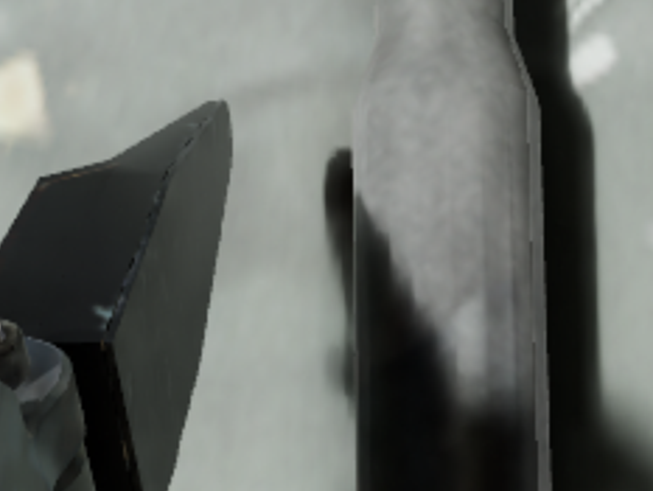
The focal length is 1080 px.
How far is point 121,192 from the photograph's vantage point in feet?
0.312

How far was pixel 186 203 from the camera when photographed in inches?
4.06

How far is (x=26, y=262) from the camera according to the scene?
85 millimetres

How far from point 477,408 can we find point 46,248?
54mm

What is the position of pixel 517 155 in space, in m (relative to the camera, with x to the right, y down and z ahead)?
(0.023, -0.011, 0.128)

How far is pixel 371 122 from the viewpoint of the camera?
131mm

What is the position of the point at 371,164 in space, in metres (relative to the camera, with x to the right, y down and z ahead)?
(0.005, -0.010, 0.130)

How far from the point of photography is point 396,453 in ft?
0.397

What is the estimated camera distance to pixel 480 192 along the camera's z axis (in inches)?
4.90

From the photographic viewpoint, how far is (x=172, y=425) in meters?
0.094

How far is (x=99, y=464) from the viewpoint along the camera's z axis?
0.081m

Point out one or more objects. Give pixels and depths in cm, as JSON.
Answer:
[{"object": "hammer", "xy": [461, 281], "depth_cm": 12.2}]
